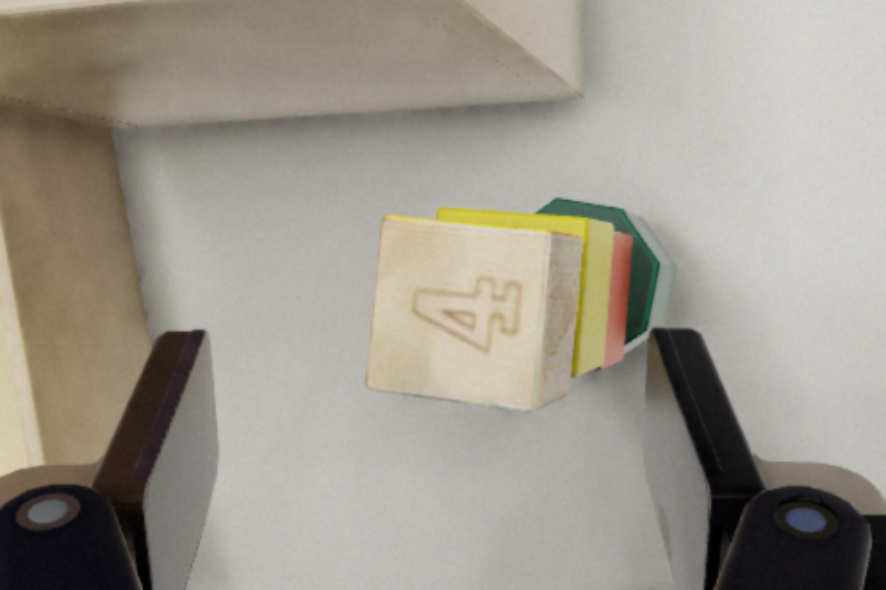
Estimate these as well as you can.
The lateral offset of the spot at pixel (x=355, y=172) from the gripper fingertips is 1 inch left.
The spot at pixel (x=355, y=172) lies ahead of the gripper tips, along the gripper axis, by 7 inches.
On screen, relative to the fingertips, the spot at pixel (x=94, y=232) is higher.
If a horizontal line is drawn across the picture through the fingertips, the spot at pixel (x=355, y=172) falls above it.
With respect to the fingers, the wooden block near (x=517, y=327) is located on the right.
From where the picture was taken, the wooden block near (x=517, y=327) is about 8 inches away.
